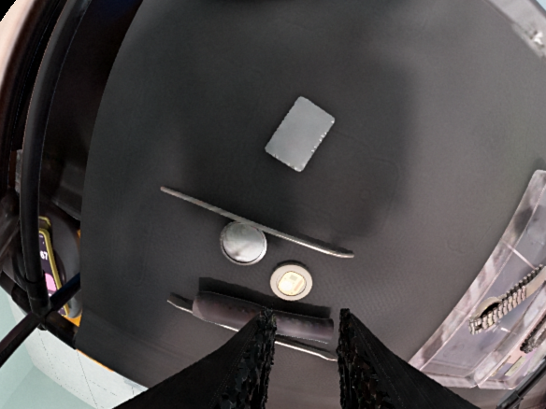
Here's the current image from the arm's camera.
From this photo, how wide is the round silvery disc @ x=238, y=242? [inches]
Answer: 1.0
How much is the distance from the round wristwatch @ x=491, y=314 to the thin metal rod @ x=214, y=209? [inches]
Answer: 7.4
